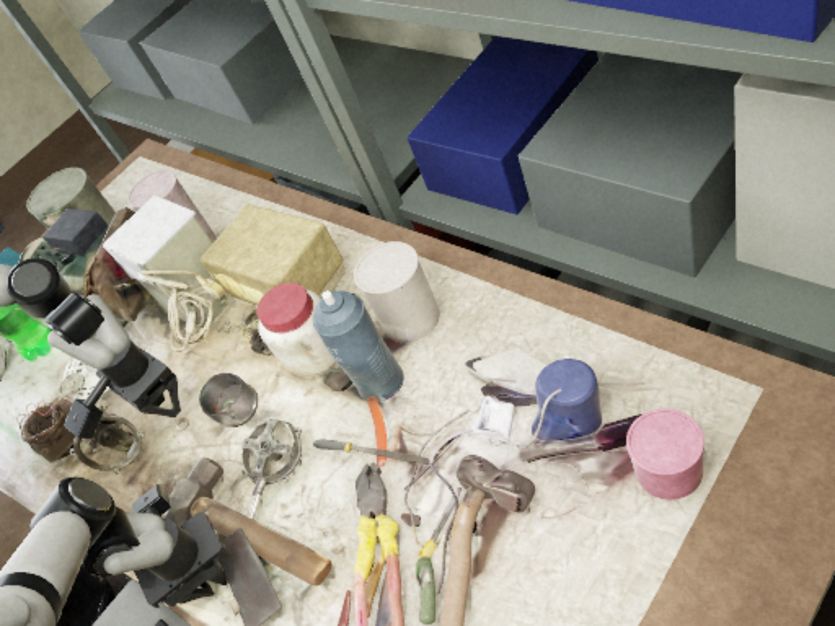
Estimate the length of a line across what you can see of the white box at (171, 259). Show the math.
Actual span ≈ 21.0 cm
Edges: (135, 212), (216, 316)
Span in pixels = √((216 - 135)² + (316 - 212)²) = 132 px
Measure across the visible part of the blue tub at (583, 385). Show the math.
Actual span ≈ 10.5 cm
Edges: (566, 358), (566, 439)
Span in pixels = 439 - 358 = 81 px
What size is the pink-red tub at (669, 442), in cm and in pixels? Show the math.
Actual span ≈ 10.3 cm
Edges: (665, 409), (665, 500)
Span in pixels = 500 - 409 = 91 px
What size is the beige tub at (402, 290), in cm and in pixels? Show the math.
Actual span ≈ 15.0 cm
Edges: (375, 246), (421, 338)
Span in pixels = √((421 - 375)² + (338 - 246)²) = 103 px
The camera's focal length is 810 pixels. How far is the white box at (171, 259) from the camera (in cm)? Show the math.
Depth = focal length × actual span / span in pixels = 810 × 21.0 / 132 = 128.9 cm
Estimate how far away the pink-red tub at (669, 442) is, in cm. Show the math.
Depth = focal length × actual span / span in pixels = 810 × 10.3 / 91 = 91.7 cm
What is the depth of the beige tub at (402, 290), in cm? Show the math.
Depth = focal length × actual span / span in pixels = 810 × 15.0 / 103 = 118.0 cm
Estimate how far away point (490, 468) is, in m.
0.95
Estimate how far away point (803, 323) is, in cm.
103.1
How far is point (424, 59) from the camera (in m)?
1.68
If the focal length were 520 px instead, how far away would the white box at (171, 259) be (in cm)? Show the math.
Depth = focal length × actual span / span in pixels = 520 × 21.0 / 132 = 82.7 cm
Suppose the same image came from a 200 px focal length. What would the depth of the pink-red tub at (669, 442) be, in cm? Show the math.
Depth = focal length × actual span / span in pixels = 200 × 10.3 / 91 = 22.6 cm
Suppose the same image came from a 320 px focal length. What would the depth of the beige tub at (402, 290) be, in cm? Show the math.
Depth = focal length × actual span / span in pixels = 320 × 15.0 / 103 = 46.6 cm
